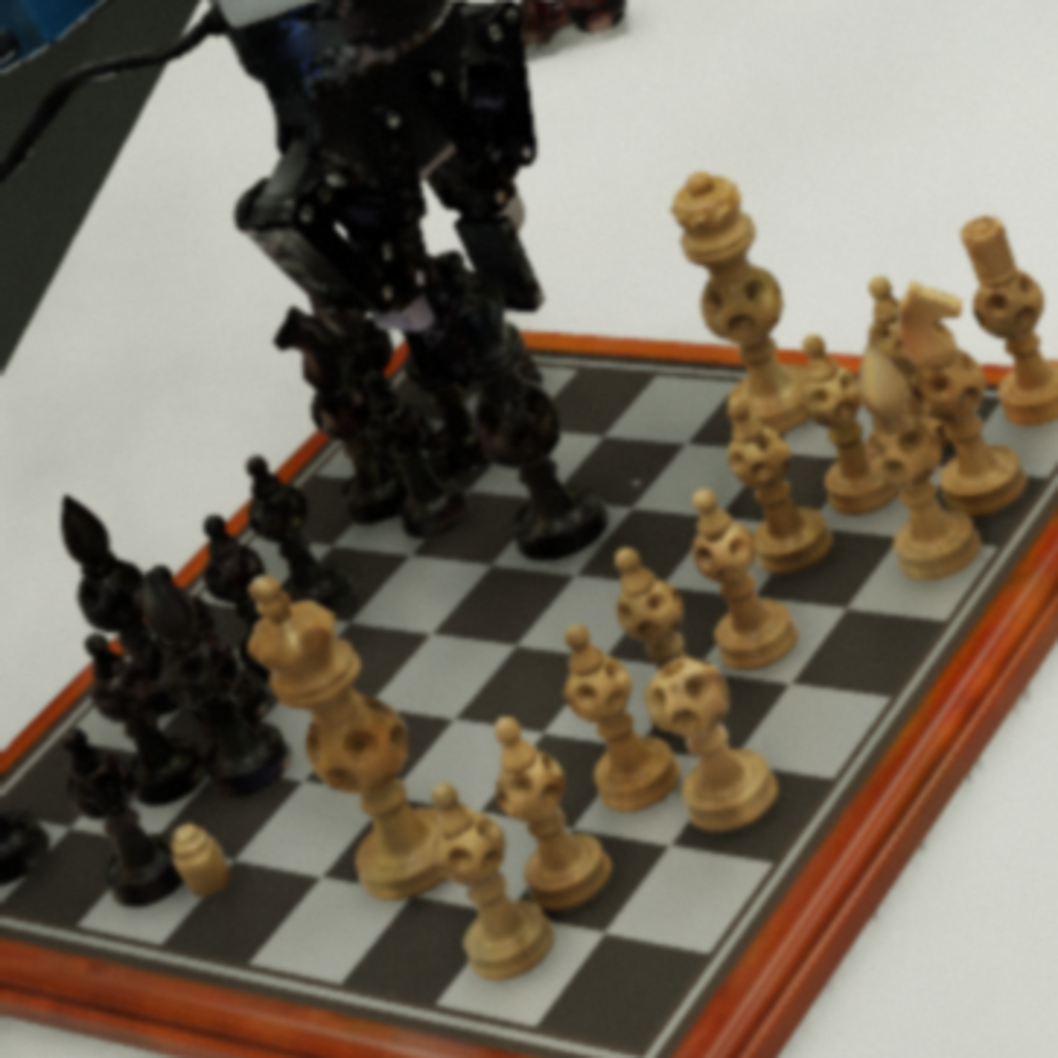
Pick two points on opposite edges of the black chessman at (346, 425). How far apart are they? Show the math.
Physical span ≈ 9.1 cm
Edges: (296, 306), (387, 521)
Span in the image = √((387 - 296)² + (521 - 306)²) = 233 px
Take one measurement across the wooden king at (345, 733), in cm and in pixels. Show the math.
Physical span ≈ 3.0 cm
Edges: (306, 752), (393, 710)
Span in the image = √((393 - 306)² + (752 - 710)²) = 97 px
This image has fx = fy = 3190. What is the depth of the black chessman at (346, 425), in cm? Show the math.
Depth = focal length · physical span / span in the image = 3190 · 9.1 / 233 = 124.6 cm
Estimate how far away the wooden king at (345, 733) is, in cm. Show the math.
Depth = focal length · physical span / span in the image = 3190 · 3.0 / 97 = 98.7 cm
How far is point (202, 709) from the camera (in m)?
1.124
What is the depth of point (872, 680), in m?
1.046
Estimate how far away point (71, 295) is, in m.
1.483
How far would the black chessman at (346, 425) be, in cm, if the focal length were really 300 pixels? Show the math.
Depth = focal length · physical span / span in the image = 300 · 9.1 / 233 = 11.7 cm
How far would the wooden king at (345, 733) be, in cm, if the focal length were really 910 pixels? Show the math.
Depth = focal length · physical span / span in the image = 910 · 3.0 / 97 = 28.1 cm
